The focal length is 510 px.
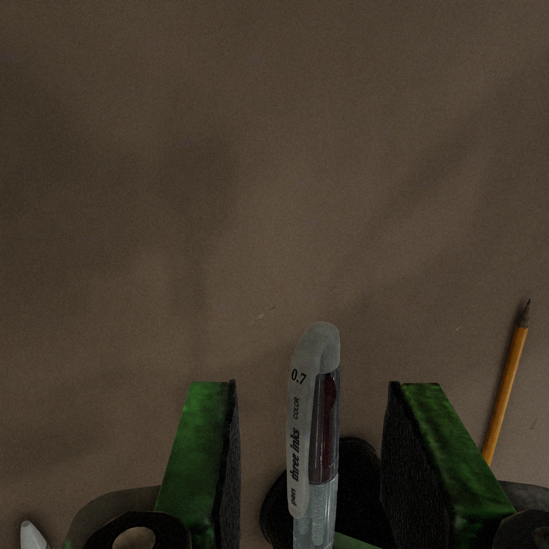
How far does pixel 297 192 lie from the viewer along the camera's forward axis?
20.7 cm

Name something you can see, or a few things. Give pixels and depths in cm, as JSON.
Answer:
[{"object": "pencil", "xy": [491, 441], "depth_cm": 37.3}, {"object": "pen", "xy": [315, 441], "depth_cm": 11.1}]

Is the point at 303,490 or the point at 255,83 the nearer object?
the point at 303,490

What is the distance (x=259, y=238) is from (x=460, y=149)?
0.355ft

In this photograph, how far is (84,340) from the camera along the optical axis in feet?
0.624

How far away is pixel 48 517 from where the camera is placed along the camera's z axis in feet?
0.714

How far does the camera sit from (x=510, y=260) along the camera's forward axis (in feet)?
0.975

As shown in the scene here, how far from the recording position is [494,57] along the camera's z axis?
225 millimetres

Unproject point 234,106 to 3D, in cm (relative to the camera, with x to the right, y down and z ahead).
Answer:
(-1.4, -5.9, 17.9)

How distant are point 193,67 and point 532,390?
344 mm

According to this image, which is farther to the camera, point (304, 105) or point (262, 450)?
point (262, 450)

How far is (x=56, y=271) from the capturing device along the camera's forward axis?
0.571ft

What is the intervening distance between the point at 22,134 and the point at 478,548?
0.503 ft

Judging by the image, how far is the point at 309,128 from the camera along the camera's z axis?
19.7 centimetres

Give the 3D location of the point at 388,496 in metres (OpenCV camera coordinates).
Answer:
(0.020, 0.039, 0.091)

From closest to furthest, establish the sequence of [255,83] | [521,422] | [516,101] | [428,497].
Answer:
[428,497] → [255,83] → [516,101] → [521,422]

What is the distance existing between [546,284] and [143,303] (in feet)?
0.851

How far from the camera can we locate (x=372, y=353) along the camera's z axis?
0.274 meters
